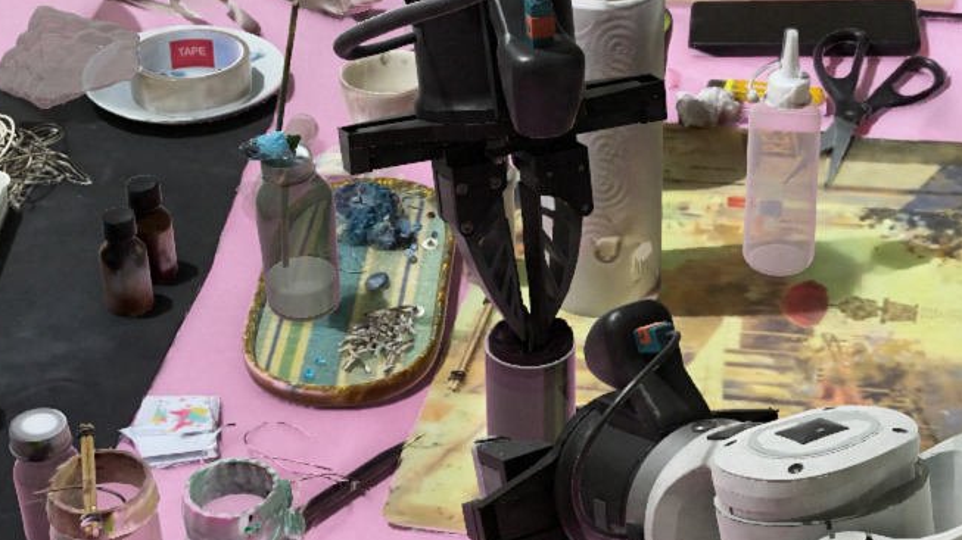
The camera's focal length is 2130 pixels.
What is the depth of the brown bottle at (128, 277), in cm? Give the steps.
Actual size ≈ 2.8 cm
Edge pixels: (103, 281), (150, 274)
Apparent size = √((150 - 103)² + (281 - 274)²) = 48 px
Distance from the camera = focal length × actual size / apparent size = 2130 × 2.8 / 48 = 124.2 cm
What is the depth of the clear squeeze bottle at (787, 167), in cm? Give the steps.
Actual size ≈ 4.2 cm
Edge pixels: (746, 167), (818, 168)
Apparent size = √((818 - 746)² + (168 - 167)²) = 72 px
Distance from the camera = focal length × actual size / apparent size = 2130 × 4.2 / 72 = 124.2 cm
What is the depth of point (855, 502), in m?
0.738
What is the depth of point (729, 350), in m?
1.231
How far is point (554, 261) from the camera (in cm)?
97.4
